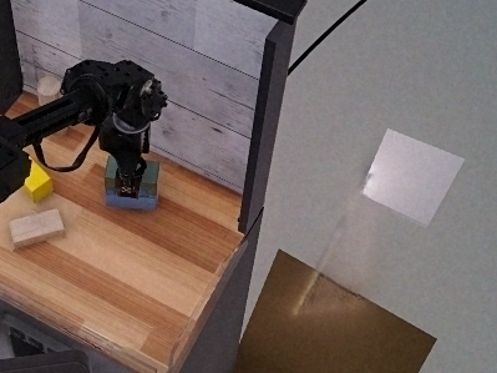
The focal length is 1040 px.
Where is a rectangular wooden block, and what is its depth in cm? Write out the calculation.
Pixel: (21, 237)
Edges: (11, 235), (61, 220)
Size in the image = sqrt((61 - 11)**2 + (235 - 220)**2) = 52 px
Actual size ~ 6.0 cm
Distance = focal length * actual size / size in the image = 1040 * 6.0 / 52 = 120.0 cm
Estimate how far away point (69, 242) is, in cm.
120.2
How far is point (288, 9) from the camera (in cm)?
90.8
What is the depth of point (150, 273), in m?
1.177
